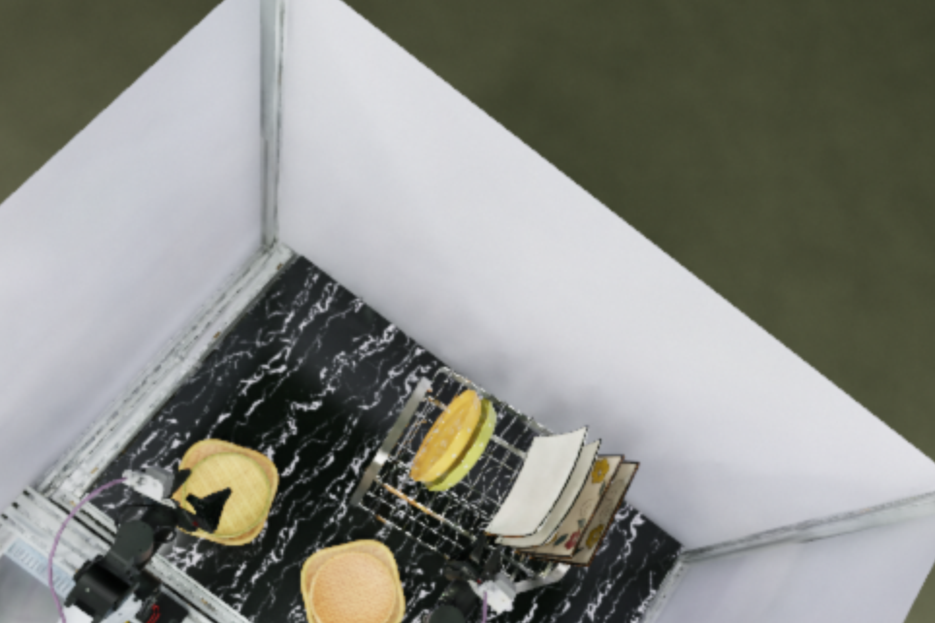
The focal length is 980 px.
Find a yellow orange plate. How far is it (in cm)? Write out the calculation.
Pixel: (454, 427)
Endpoints: (418, 481), (476, 393)
Apparent span = sqrt((476 - 418)^2 + (481 - 393)^2) = 105 px
Actual span: about 18.6 cm
Distance from the camera = focal length * actual span / apparent span = 980 * 18.6 / 105 = 173.6 cm
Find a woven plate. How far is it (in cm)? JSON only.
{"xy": [386, 559], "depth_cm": 208.2}
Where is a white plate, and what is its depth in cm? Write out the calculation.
Pixel: (544, 490)
Endpoints: (509, 537), (565, 433)
Apparent span = sqrt((565 - 509)^2 + (537 - 433)^2) = 118 px
Actual span: about 21.9 cm
Distance from the camera = focal length * actual span / apparent span = 980 * 21.9 / 118 = 181.9 cm
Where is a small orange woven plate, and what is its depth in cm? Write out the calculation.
Pixel: (344, 598)
Endpoints: (308, 594), (397, 594)
Apparent span = 397 - 308 = 89 px
Actual span: about 18.3 cm
Distance from the camera = focal length * actual span / apparent span = 980 * 18.3 / 89 = 201.5 cm
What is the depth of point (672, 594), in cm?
226.6
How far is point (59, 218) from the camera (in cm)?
133.9
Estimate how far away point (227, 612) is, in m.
2.02
